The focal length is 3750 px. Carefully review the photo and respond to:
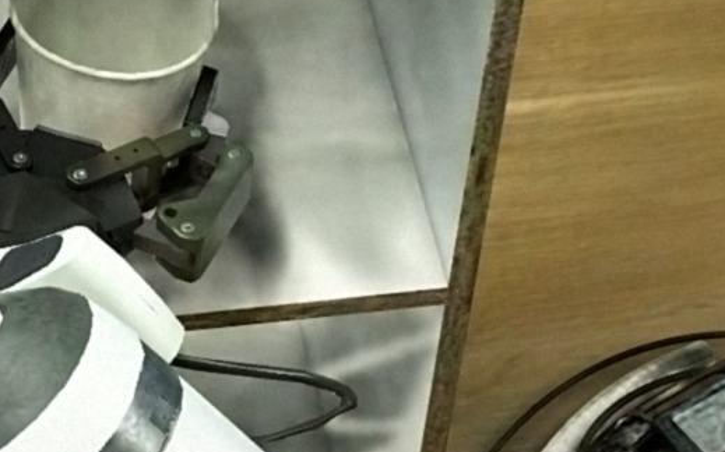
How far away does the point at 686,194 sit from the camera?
2127 millimetres

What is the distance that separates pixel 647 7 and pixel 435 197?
58.6cm

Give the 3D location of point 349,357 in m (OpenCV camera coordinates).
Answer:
(-0.006, 0.066, 1.889)

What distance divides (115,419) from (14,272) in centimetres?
12.5

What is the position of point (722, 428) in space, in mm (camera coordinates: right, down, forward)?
(189, 107, 1978)

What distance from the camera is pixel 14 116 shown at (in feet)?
5.567

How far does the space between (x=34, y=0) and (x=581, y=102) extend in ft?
2.070

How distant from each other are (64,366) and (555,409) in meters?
0.733

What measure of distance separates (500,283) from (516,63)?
168mm

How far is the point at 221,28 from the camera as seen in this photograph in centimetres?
174.4

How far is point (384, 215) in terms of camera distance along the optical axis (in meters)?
1.678

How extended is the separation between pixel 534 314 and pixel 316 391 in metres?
0.144

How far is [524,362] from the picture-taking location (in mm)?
2038

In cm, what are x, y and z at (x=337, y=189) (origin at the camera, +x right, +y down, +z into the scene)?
(-1.1, -1.7, 168.6)

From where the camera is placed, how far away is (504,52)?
154.2 centimetres

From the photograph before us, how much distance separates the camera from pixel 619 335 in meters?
2.056

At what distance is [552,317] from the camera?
2.060 m

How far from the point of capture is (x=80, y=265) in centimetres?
141.1
